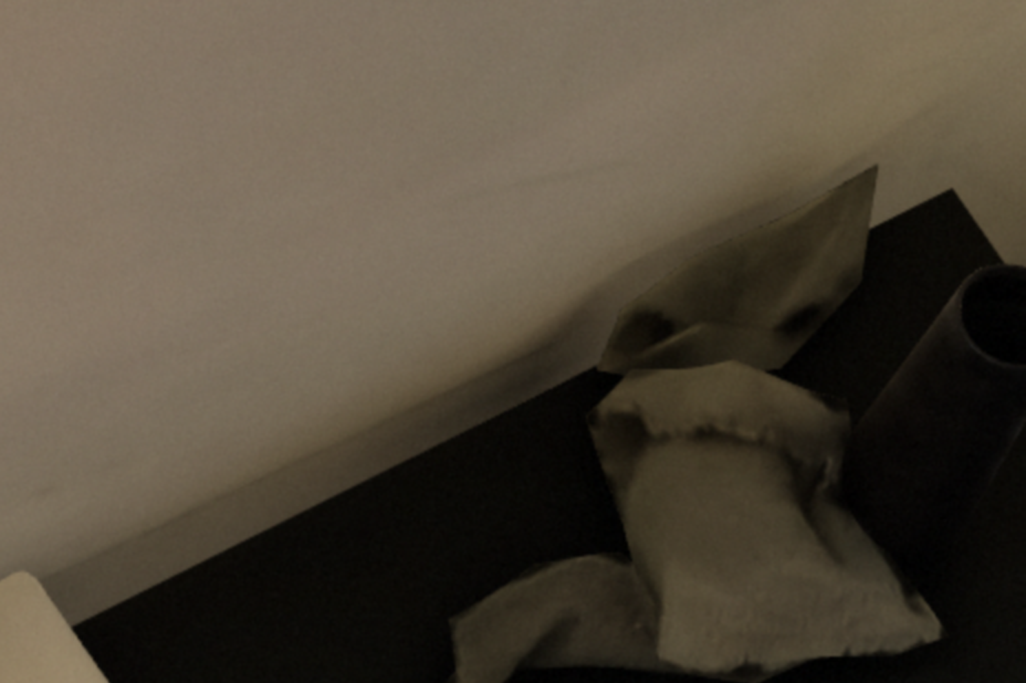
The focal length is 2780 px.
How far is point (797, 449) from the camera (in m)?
0.893
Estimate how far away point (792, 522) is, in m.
0.886
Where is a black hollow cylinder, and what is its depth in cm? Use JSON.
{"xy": [956, 414], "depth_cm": 82.9}
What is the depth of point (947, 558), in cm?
93.3
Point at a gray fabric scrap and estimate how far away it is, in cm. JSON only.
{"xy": [717, 465], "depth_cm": 89.4}
